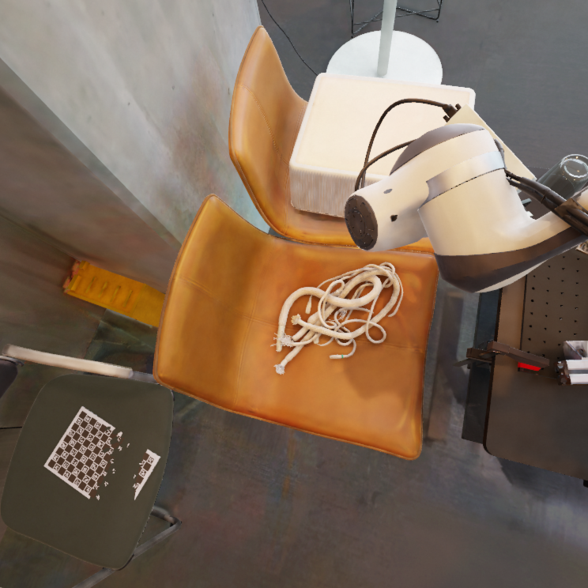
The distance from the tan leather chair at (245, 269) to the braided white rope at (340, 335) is 25.9 centimetres.
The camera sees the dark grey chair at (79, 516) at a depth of 104.5 centimetres.
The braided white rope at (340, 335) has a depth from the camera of 82.5 centimetres.
